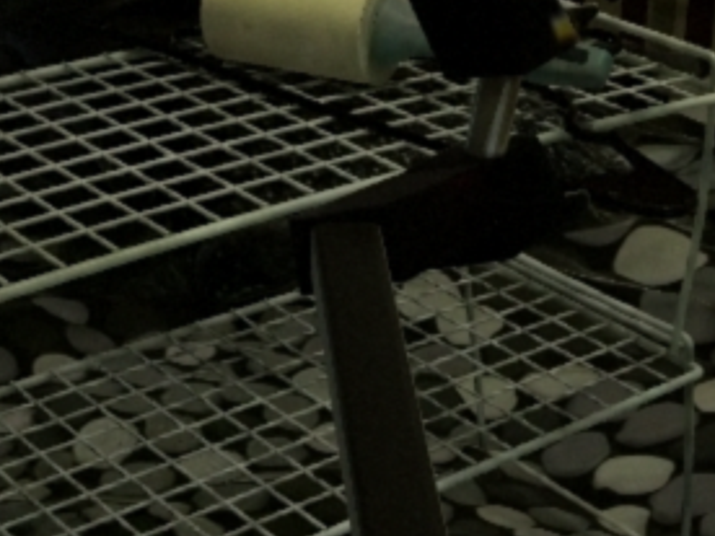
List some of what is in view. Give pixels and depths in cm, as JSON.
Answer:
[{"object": "lint roller", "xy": [317, 11], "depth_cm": 100.2}]

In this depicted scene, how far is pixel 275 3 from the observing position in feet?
3.324

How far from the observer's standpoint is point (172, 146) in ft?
5.118

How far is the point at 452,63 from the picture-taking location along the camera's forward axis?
0.604 m

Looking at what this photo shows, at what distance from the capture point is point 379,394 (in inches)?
19.51

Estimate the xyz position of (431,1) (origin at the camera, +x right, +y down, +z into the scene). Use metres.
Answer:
(0.024, -0.087, 0.595)

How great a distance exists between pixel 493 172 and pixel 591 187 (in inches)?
9.85

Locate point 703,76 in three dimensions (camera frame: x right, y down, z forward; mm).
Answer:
(349, -194, 1815)

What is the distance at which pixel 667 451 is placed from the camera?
1.339 meters

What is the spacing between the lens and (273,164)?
1.525 metres

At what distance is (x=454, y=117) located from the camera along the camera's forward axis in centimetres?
159.9

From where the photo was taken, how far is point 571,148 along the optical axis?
1614 millimetres
